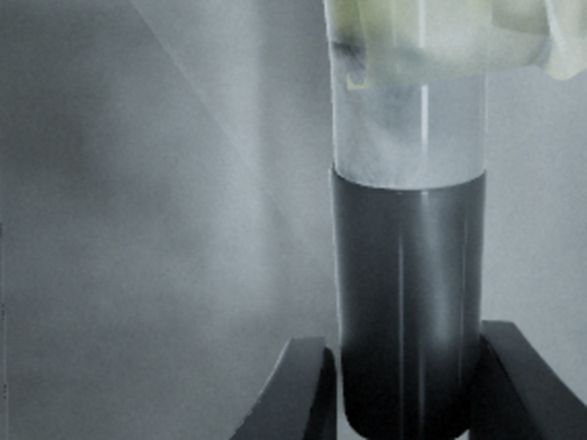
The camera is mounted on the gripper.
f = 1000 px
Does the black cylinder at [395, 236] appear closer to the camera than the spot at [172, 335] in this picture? yep
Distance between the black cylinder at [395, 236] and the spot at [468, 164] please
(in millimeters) 10 millimeters
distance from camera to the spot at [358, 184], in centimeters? 9.8 centimeters
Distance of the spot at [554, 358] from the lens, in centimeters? 14.1 centimeters
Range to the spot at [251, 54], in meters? 0.130 meters
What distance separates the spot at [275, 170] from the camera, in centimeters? 13.6 centimeters
